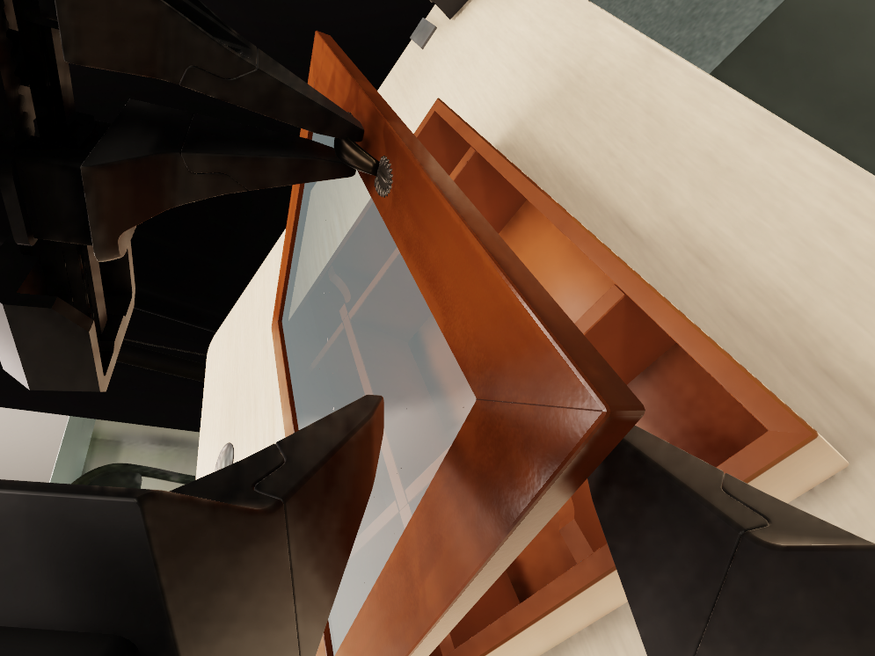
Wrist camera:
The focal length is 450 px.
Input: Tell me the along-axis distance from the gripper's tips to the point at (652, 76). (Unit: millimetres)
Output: 166 millimetres.
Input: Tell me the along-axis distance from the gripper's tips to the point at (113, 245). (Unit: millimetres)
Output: 27 millimetres.
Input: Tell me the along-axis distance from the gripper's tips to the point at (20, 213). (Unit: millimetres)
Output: 21 millimetres.
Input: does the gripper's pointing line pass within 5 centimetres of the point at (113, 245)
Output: No.
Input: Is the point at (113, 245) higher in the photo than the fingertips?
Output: Yes.
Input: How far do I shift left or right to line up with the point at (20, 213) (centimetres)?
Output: Left by 11.8 centimetres.
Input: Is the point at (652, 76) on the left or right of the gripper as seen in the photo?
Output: Right.
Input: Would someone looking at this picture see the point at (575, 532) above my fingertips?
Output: No.
